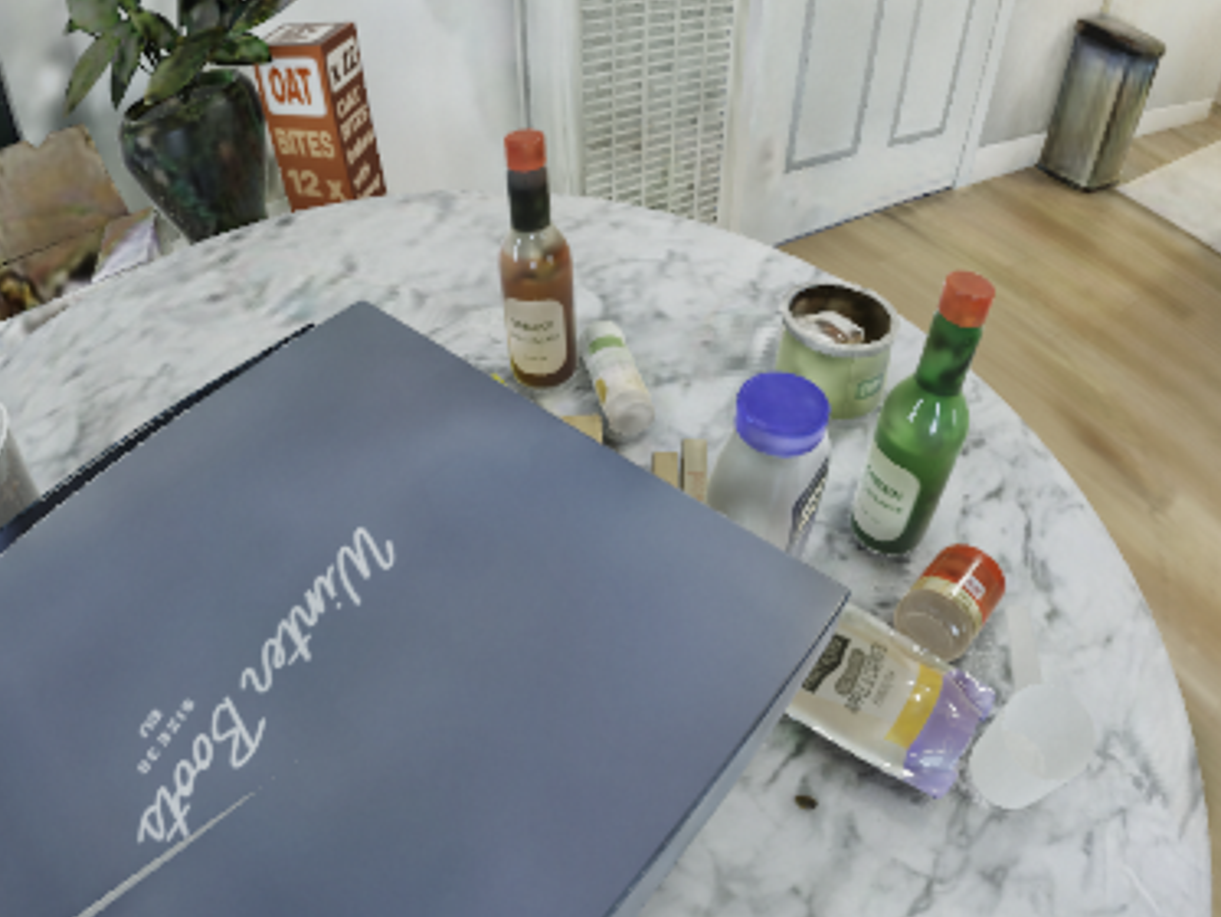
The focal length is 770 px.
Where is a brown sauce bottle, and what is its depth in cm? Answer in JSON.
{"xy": [545, 309], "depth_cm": 46.8}
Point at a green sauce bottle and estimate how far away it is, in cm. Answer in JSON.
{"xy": [898, 512], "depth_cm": 41.6}
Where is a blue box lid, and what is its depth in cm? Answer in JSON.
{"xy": [129, 673], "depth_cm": 19.9}
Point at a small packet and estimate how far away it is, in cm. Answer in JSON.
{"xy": [865, 673], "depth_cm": 36.7}
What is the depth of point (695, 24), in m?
1.235
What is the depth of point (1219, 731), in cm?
116.7
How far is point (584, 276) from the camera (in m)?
0.615
